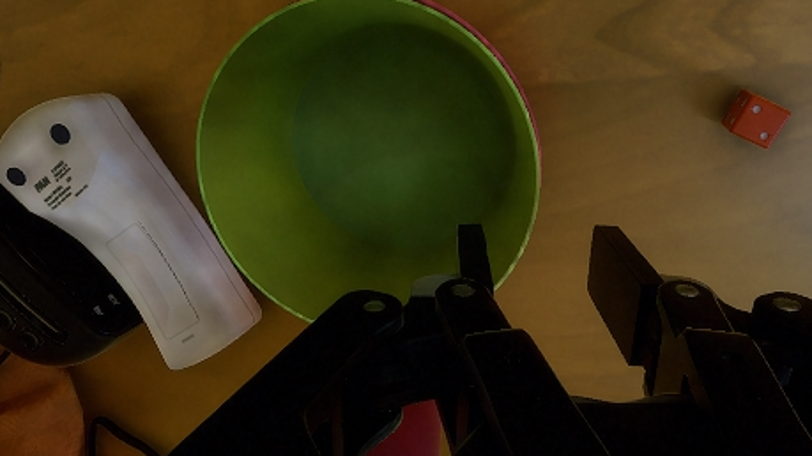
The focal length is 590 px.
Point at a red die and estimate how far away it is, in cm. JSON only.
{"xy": [766, 121], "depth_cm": 20.7}
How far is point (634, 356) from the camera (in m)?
0.137
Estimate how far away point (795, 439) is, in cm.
7.8
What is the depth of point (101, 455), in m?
0.351
